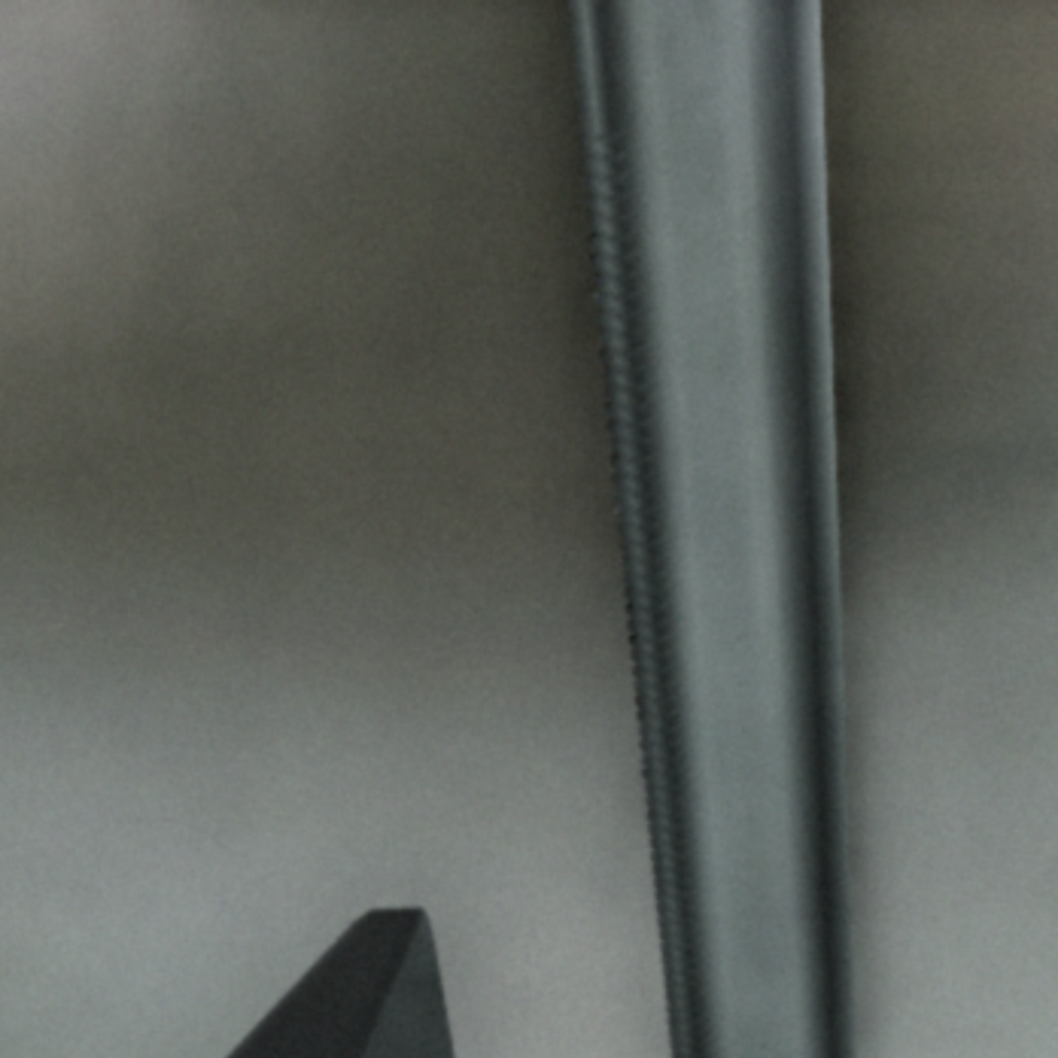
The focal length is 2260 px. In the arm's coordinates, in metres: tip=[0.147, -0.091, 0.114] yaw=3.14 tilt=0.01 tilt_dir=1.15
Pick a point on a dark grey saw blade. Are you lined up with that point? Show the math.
Dark grey saw blade: pixel (712, 104)
Spot straight below the gripper: (837, 736)
Error right in the image: about -0.005 m
Error up in the image: about 0.038 m
Image right, in the arm's axes = (cos(yaw), sin(yaw)) = (cos(3.14), sin(3.14)) = (-1.000, 0.002)
Image up, in the arm's axes = (-sin(yaw), cos(yaw)) = (-0.002, -1.000)
Move = error right * image right + error up * image up = -0.005 * (-1.000, 0.002) + 0.038 * (-0.002, -1.000) = (0.005, -0.038) m
Target = tip + move = (0.147, -0.091) + (0.005, -0.038) = (0.152, -0.129) m
Length of the move = sqrt(0.005^2 + (-0.038)^2) = 0.038 m
Lined up (within 0.02 m)? 0.038 >= 0.02, so no
